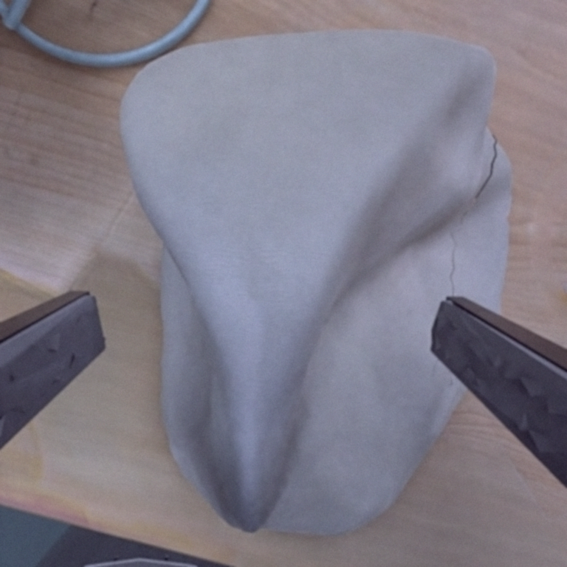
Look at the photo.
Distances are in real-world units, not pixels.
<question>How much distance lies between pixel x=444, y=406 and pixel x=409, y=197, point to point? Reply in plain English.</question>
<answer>They're about 0.123 m apart.</answer>
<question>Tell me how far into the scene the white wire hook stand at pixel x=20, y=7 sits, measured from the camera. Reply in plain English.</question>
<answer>Its depth is about 0.152 m.</answer>
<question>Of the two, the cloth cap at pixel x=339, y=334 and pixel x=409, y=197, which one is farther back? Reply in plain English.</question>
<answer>I think the cloth cap at pixel x=339, y=334.</answer>
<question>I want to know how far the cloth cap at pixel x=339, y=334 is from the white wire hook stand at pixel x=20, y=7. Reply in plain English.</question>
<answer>0.250 m or so.</answer>
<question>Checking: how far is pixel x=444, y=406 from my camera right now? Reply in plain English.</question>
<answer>Somewhere near 0.147 m.</answer>
